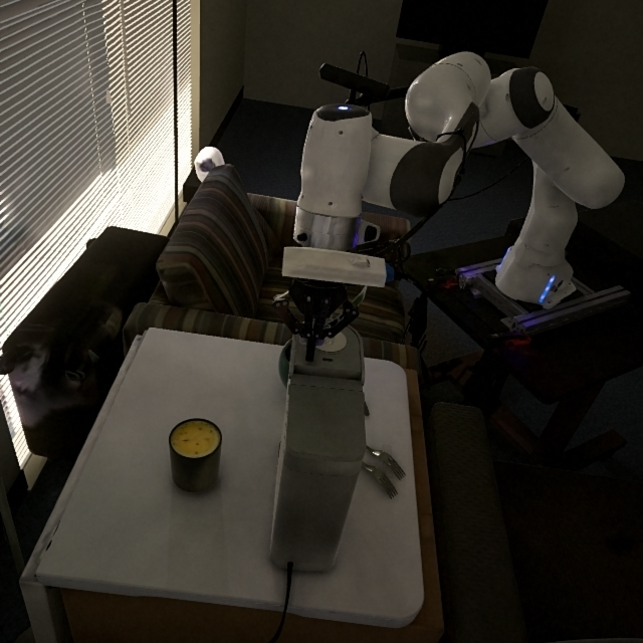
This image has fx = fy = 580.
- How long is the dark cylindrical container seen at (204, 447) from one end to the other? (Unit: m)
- approximately 0.128m
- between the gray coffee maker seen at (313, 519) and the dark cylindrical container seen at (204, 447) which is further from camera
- the dark cylindrical container
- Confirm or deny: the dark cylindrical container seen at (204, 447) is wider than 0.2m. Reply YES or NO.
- NO
